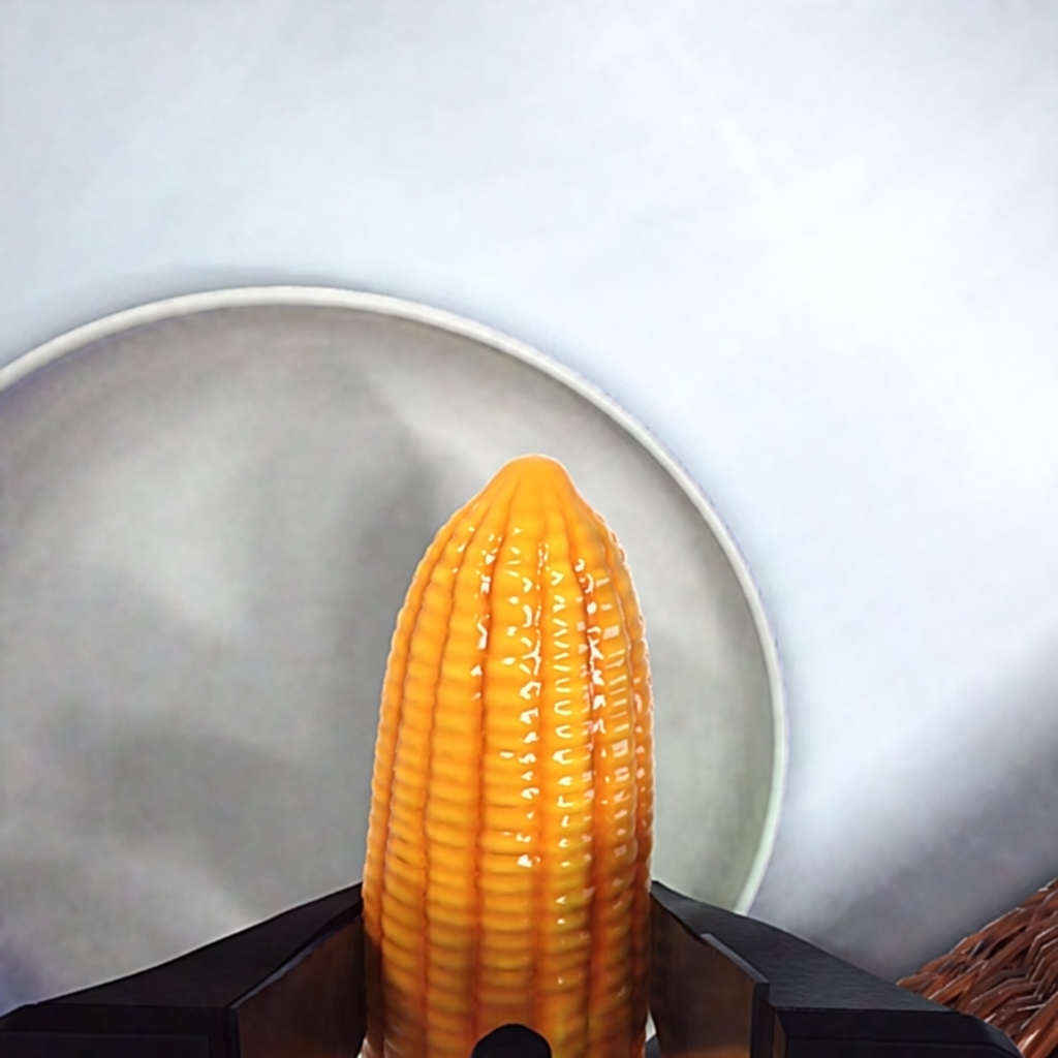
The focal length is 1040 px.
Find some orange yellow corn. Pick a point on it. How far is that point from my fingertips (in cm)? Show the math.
Where the fingertips would meet: pixel (508, 888), depth ≈ 18.9 cm
Orange yellow corn: pixel (521, 936), depth ≈ 14.8 cm
Ahead = object depth − fingertip depth = 14.8 − 18.9 = -4.1 cm
Right of the fingertips ≈ 0.3 cm
Down from the fingertips ≈ -0.7 cm
Straight-line distance = √(ahead² + right² + down²) = √((-4.1)² + 0.3² + (-0.7)²) = 4.2 cm
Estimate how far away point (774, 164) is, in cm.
20.8
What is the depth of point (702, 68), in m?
0.203
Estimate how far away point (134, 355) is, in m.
0.198
